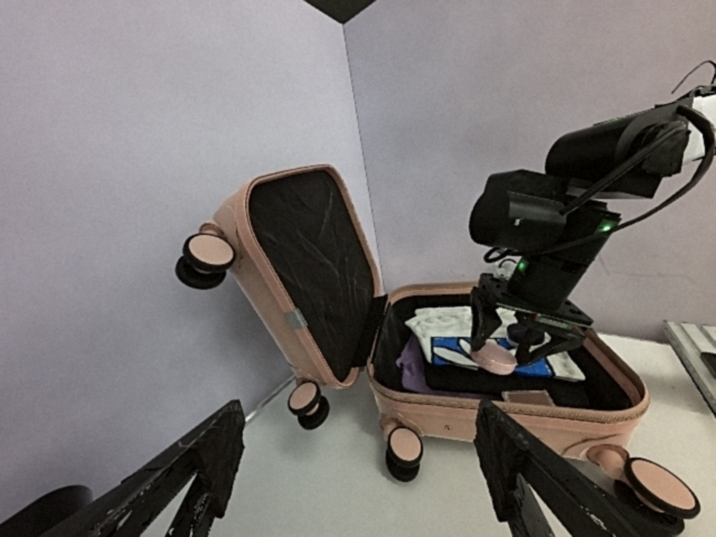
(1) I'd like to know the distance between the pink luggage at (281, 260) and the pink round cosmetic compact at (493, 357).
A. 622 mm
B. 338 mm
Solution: B
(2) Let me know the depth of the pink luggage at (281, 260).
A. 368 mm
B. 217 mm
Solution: A
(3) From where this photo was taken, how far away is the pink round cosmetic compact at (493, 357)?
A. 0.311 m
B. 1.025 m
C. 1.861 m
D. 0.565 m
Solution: A
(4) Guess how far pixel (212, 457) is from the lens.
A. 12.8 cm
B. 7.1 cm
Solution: B
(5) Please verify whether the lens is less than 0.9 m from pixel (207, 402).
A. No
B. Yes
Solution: B
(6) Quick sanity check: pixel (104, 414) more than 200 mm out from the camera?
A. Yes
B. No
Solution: A
